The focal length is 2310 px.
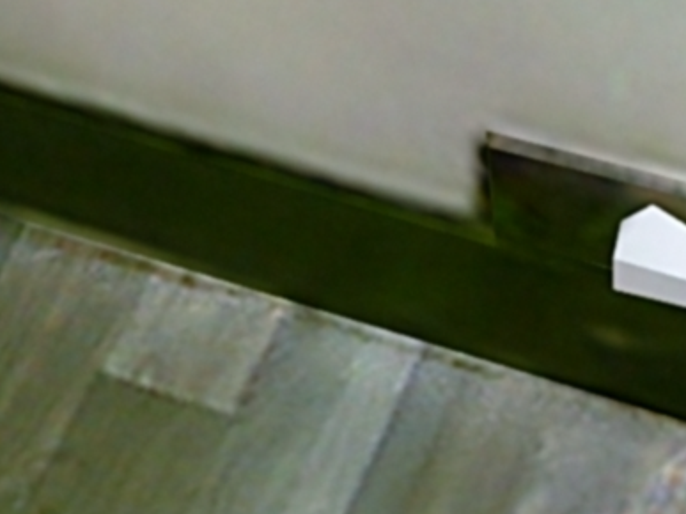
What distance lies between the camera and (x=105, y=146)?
1.01 metres

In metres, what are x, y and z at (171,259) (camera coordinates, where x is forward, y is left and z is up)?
(1.067, 0.079, -0.001)

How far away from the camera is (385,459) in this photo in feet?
3.30

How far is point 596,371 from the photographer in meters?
1.00

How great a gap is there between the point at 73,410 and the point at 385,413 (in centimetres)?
13.9

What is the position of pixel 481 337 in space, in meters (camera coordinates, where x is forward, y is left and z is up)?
(1.014, -0.061, -0.035)

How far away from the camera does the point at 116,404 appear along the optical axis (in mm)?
1035

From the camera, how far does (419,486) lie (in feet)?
3.27

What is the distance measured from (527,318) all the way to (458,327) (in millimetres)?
40

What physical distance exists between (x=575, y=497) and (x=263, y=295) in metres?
0.17

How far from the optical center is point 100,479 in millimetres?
1015

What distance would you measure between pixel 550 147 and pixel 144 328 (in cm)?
25.4

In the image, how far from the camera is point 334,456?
1010mm

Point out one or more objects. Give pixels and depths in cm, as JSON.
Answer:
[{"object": "white power plug", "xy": [678, 256], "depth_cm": 86.3}]

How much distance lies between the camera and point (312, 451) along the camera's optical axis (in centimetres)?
101.3
